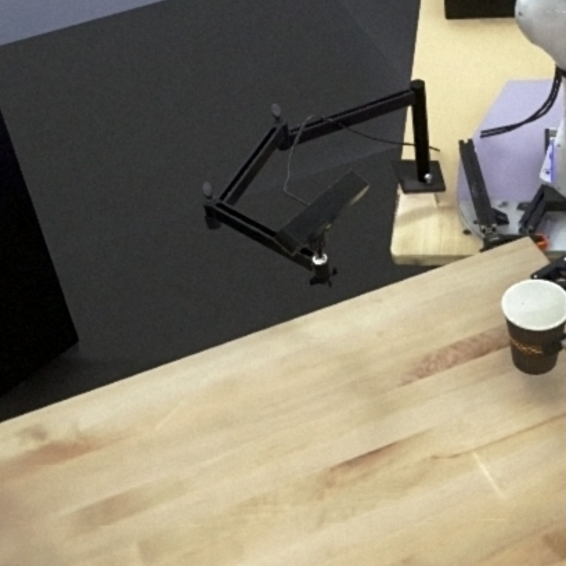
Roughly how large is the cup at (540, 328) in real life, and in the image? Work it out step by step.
Actual span ≈ 12.5 cm
Opposite edges: (530, 279), (549, 370)
Span in pixels = √((549 − 530)² + (370 − 279)²) = 93 px
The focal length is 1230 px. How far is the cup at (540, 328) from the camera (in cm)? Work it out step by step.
Depth = focal length × actual span / span in pixels = 1230 × 12.5 / 93 = 165.3 cm
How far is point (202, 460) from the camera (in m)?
1.615
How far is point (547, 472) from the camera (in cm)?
155.2
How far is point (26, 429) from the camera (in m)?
1.682
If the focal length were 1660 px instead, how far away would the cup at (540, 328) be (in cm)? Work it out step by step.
Depth = focal length × actual span / span in pixels = 1660 × 12.5 / 93 = 223.1 cm
